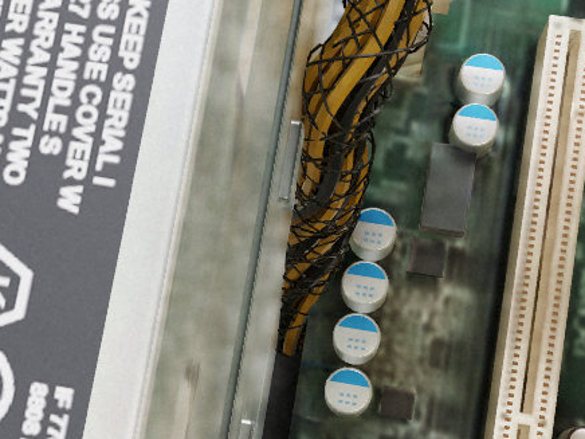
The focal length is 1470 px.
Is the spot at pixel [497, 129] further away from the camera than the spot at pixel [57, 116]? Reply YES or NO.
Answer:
YES
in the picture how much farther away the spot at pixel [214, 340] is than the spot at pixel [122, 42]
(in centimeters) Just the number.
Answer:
3.8
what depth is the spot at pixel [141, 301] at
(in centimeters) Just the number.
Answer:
10.4
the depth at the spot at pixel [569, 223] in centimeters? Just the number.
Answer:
24.0
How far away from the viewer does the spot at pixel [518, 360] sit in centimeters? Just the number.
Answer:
23.6
